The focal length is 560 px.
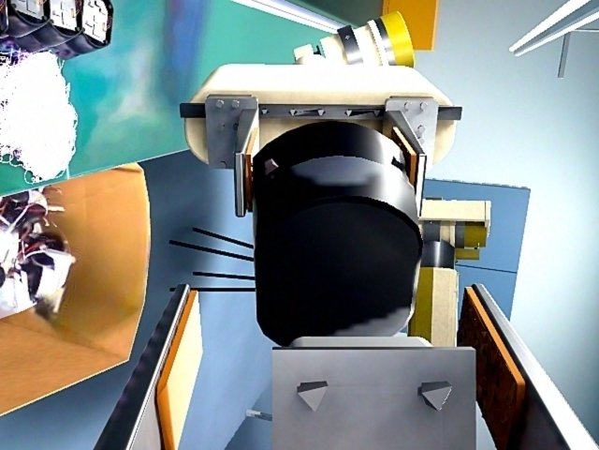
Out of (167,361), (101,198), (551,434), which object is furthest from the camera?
(101,198)

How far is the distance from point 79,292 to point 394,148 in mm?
1746

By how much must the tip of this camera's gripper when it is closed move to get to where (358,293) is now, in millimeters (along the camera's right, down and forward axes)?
(13, -4, 34)

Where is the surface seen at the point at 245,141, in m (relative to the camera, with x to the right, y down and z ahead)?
(-0.022, -0.034, 0.229)

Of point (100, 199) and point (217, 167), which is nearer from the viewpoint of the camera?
point (217, 167)

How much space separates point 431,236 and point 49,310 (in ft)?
4.743

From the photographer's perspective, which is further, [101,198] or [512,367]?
[101,198]

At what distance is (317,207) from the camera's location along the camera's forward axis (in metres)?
0.199

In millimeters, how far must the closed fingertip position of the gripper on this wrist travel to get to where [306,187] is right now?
49

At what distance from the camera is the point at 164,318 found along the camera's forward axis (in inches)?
6.33

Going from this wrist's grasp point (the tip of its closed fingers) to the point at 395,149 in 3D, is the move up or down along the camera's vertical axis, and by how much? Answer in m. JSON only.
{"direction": "up", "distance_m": 0.061}

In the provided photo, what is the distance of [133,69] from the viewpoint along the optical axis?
1.065 meters

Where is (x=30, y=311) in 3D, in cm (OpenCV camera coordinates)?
(-87.3, 28.1, 181.5)

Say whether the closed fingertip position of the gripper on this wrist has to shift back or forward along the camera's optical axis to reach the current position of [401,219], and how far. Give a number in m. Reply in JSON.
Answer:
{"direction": "forward", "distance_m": 0.021}

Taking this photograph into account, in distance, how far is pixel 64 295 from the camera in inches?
70.74

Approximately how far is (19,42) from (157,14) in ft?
1.440

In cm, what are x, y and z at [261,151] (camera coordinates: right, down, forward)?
(-1.5, -2.9, 22.1)

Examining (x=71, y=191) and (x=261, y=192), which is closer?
(x=261, y=192)

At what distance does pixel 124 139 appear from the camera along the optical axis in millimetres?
1062

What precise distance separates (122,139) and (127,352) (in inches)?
34.88

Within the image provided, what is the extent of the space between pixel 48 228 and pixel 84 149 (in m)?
0.790

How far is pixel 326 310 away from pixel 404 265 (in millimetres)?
36

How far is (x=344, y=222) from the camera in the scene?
0.666 ft

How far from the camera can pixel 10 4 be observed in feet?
2.109

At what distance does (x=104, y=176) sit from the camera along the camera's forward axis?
1674 millimetres

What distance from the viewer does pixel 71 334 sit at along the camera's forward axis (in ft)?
5.807

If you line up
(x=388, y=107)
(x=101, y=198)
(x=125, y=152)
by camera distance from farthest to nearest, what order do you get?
(x=101, y=198), (x=125, y=152), (x=388, y=107)
